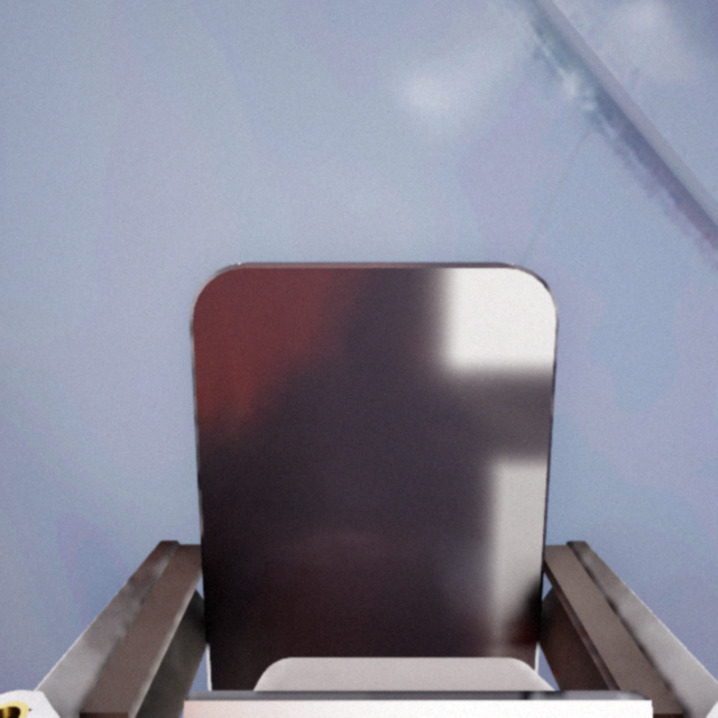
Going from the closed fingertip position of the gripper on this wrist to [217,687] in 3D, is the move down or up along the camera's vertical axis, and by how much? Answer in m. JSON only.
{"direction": "down", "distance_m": 0.024}

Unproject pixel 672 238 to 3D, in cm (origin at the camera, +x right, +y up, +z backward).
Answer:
(6.8, 2.6, -13.4)

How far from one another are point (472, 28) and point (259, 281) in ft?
0.22

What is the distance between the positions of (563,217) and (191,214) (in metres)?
0.08

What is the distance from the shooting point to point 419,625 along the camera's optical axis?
5.53 inches

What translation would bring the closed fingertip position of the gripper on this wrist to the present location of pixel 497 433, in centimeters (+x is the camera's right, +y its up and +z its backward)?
(2.6, 3.6, 3.1)

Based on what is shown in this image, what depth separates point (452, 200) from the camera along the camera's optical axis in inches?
5.23

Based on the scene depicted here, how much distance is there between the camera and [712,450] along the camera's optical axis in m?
0.14

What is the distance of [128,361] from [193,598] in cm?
5.8

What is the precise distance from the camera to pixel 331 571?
13.8 centimetres

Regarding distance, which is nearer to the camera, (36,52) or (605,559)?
(36,52)

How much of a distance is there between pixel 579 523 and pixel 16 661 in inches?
5.60

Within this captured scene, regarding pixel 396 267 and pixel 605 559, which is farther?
pixel 605 559

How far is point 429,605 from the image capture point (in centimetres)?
14.0

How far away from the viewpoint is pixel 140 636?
0.11 meters

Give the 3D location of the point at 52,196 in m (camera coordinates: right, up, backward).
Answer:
(-0.066, 0.035, -0.132)

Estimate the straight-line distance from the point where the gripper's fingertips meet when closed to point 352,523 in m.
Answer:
0.03

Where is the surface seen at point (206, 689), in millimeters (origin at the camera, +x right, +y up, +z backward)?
(-38, -83, -155)

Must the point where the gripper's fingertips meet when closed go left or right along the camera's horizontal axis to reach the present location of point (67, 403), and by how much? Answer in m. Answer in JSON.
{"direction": "left", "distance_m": 0.070}

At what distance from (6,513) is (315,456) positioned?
77 mm

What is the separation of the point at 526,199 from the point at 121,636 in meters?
0.12

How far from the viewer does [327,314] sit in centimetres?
12.7

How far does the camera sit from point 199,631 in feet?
0.46

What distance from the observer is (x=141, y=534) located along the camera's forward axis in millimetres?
147
